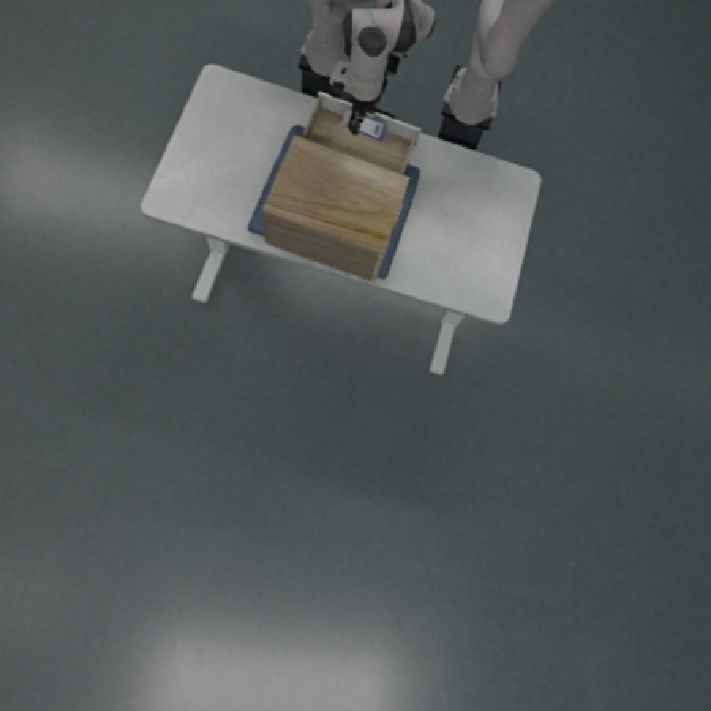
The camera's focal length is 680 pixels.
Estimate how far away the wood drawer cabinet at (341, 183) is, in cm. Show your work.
True size ≈ 35.0 cm
Opposite edges: (282, 162), (402, 205)
Size in pixels = √((402 − 282)² + (205 − 162)²) = 127 px
Depth = focal length × true size / size in pixels = 680 × 35.0 / 127 = 187.4 cm
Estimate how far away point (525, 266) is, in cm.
300.3
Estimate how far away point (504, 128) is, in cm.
320.6
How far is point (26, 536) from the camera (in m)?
2.373
